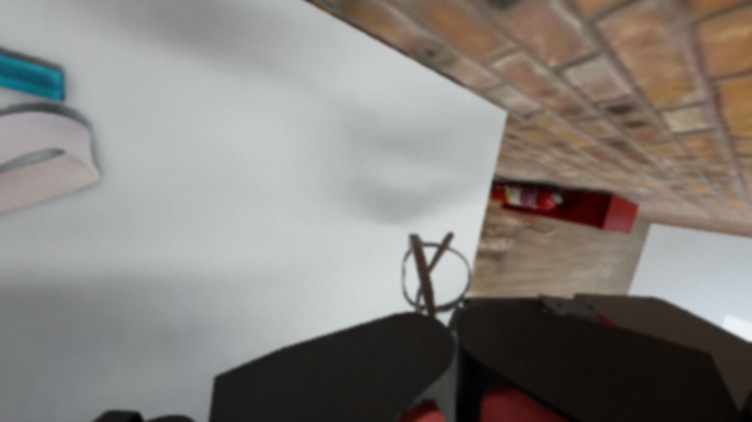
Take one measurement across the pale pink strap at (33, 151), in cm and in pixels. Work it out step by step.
True size ≈ 6.4 cm
Edges: (25, 111), (43, 200)
Size in the image = √((43 − 25)² + (200 − 111)²) = 91 px
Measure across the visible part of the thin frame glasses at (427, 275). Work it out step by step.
True size ≈ 5.1 cm
Edges: (402, 276), (470, 274)
Size in the image = √((470 − 402)² + (276 − 274)²) = 68 px
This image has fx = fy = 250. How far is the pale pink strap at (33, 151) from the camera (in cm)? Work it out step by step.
Depth = focal length × true size / size in the image = 250 × 6.4 / 91 = 17.6 cm
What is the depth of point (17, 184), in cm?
18.1
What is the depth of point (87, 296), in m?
0.214
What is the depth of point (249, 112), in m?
0.247
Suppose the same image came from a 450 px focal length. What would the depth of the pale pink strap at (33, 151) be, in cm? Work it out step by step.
Depth = focal length × true size / size in the image = 450 × 6.4 / 91 = 31.6 cm
